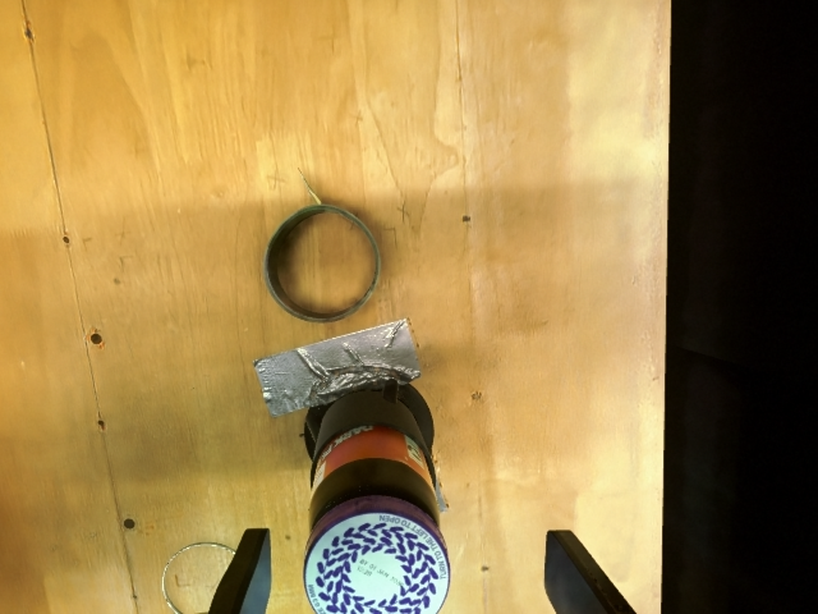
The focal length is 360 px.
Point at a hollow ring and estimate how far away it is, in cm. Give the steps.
Location: (284, 225)
Opposite edges: (299, 318), (345, 210)
Size in the image = sqrt((345 - 299)^2 + (318 - 210)^2) = 117 px
Physical size: about 8.1 cm
Distance from the camera = focal length * physical size / size in the image = 360 * 8.1 / 117 = 24.9 cm
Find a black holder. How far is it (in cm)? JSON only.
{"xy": [316, 381], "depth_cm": 28.8}
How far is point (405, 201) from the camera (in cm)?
27.1
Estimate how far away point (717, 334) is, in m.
0.46
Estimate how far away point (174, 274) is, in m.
0.28
